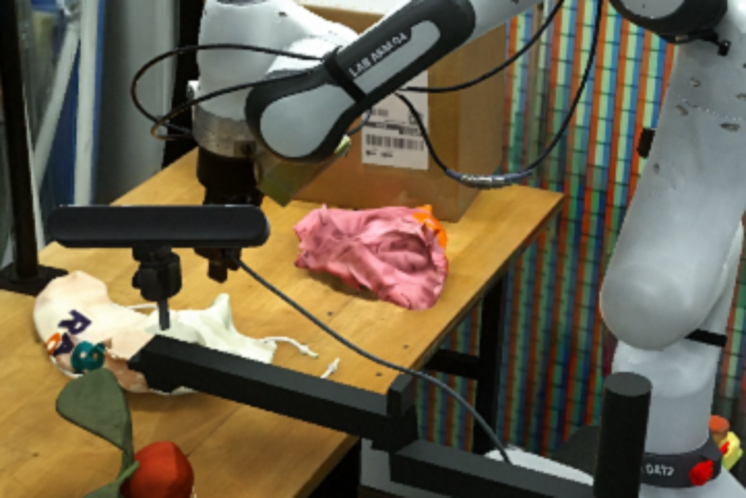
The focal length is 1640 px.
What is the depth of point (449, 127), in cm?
236.3
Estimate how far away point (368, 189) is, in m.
2.436
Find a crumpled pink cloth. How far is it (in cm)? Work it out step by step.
Position in the image: (360, 257)
Edge pixels: (297, 257), (445, 257)
Span in pixels = 445 − 297 = 148 px
Real span ≈ 20.3 cm
Depth = focal length × real span / span in pixels = 1640 × 20.3 / 148 = 224.9 cm
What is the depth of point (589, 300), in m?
2.887
